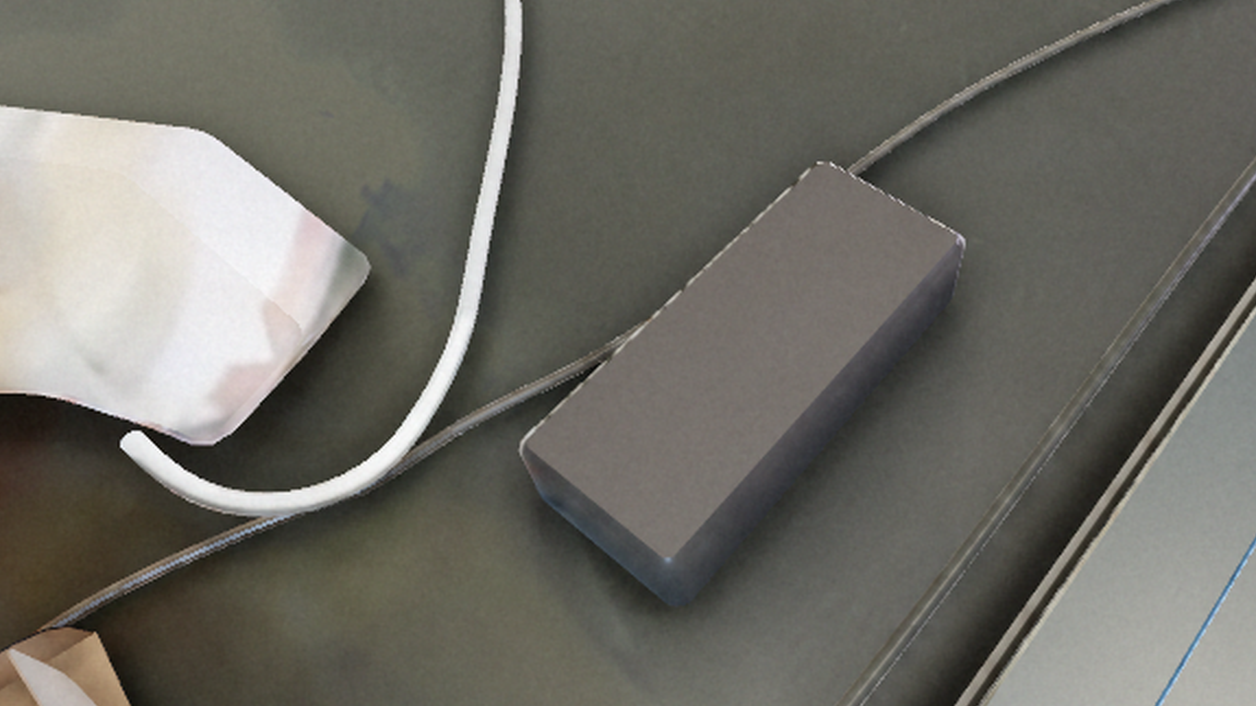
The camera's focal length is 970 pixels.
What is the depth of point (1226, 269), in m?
0.253
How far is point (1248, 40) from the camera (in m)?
0.304
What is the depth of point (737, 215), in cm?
26.9
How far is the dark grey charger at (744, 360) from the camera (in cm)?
22.7
